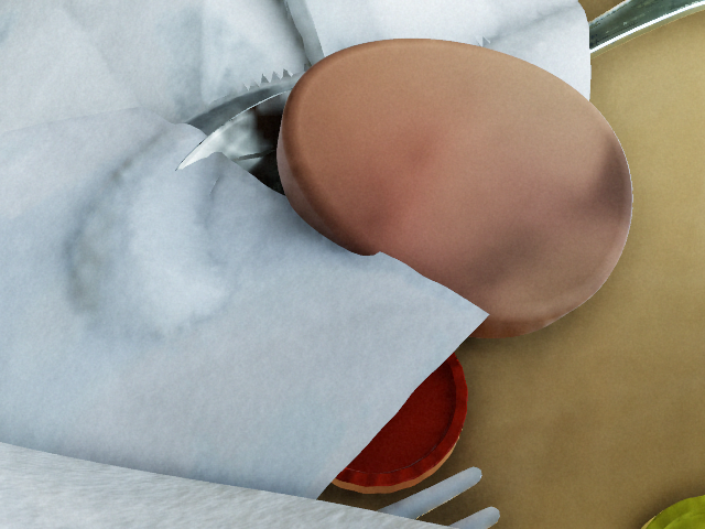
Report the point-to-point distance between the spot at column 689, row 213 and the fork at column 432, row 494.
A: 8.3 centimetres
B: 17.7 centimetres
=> A
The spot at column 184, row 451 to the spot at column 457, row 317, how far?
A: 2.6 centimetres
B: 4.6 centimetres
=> B
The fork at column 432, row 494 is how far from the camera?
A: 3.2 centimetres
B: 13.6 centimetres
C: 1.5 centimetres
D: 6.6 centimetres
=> B
